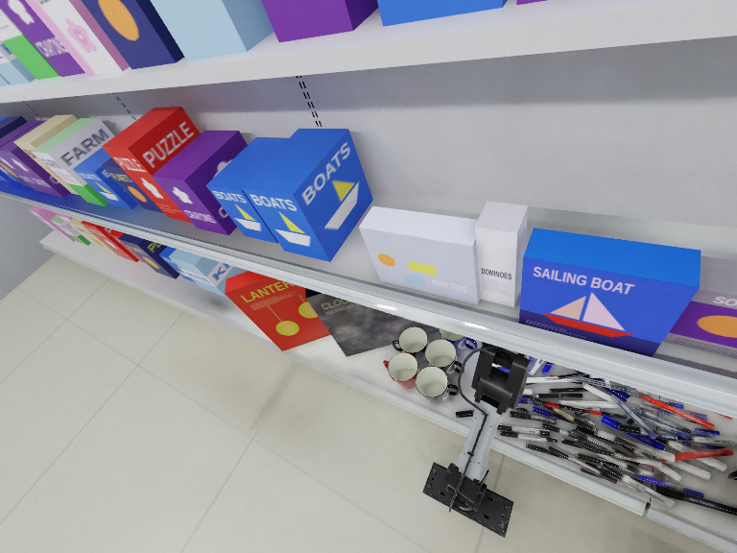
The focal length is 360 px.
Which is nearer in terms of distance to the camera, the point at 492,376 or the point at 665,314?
the point at 665,314

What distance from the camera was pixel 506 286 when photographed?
63.5cm

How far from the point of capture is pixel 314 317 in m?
1.234

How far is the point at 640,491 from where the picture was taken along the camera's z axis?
797 millimetres

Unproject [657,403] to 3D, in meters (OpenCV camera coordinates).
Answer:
(0.725, 0.319, 0.890)

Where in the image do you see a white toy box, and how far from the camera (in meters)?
(446, 272), 0.661 meters

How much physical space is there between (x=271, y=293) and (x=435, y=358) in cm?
56.2

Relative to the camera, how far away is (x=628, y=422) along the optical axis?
0.892 m

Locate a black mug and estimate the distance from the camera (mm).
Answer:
(434, 383), 1099 mm

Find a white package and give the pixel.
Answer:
[495, 243]

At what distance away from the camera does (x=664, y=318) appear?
0.474m

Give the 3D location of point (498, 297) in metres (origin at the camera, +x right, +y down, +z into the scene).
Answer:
(0.246, 0.039, 0.671)

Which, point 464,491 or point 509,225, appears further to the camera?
point 464,491

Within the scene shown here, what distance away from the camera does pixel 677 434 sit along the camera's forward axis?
84.1 centimetres

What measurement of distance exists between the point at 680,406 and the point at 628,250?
2.289 ft

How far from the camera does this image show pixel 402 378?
1138 millimetres

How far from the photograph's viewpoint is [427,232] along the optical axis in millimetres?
620

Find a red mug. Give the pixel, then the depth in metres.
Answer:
(406, 378), 1.135 metres

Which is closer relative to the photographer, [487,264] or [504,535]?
[487,264]

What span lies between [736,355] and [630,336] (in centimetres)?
14.5

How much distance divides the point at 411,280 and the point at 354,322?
40.3 centimetres
